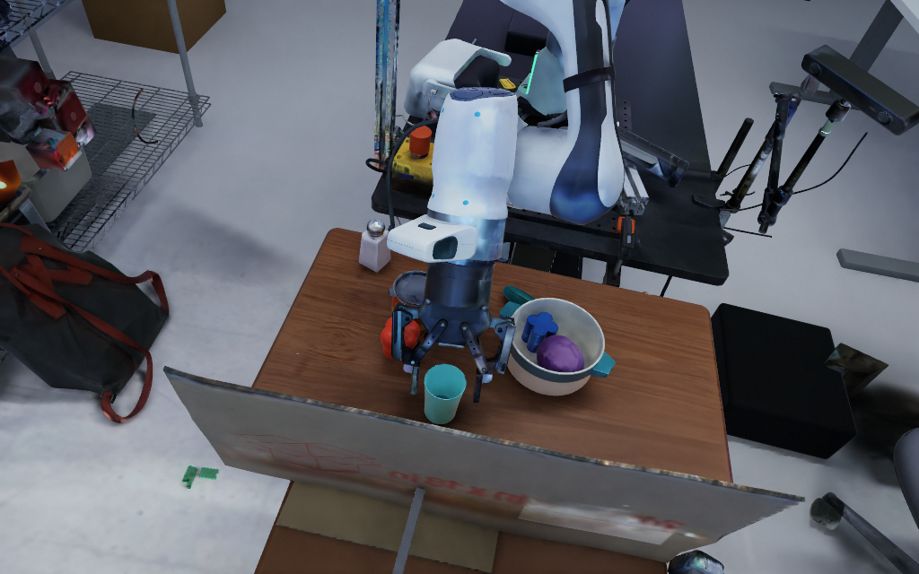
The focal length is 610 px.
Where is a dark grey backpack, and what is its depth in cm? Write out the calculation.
Location: (91, 331)
Edges: (44, 381), (97, 254)
Size in the image = sqrt((97 - 44)^2 + (381 - 254)^2) = 138 px
Actual size: about 33.3 cm
Distance = focal length * actual size / size in the image = 610 * 33.3 / 138 = 147.2 cm
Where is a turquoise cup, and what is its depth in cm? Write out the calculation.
Location: (442, 388)
Edges: (445, 364), (445, 423)
Size in the image = 423 - 364 = 59 px
Actual size: about 7.4 cm
Distance = focal length * actual size / size in the image = 610 * 7.4 / 59 = 76.5 cm
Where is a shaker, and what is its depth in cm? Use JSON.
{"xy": [374, 247], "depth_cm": 86.4}
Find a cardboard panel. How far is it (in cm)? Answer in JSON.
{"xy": [380, 475], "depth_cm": 70.9}
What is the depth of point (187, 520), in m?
1.345
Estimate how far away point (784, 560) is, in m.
1.459
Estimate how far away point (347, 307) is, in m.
0.847
